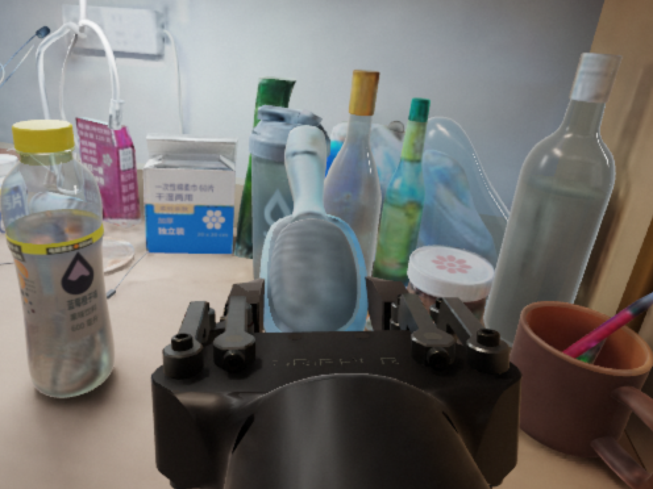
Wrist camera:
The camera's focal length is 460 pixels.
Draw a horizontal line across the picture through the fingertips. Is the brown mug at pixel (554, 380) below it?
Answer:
yes
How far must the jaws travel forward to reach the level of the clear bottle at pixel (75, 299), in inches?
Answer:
5.0 in
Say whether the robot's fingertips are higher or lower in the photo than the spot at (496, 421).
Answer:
higher
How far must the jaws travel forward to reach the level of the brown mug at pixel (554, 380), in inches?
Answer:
4.4 in
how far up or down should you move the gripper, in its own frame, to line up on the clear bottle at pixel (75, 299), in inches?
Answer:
down by 2.0 in
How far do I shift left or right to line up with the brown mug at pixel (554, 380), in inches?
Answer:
right by 7.7 in
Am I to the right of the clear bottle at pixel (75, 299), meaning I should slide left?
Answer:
yes
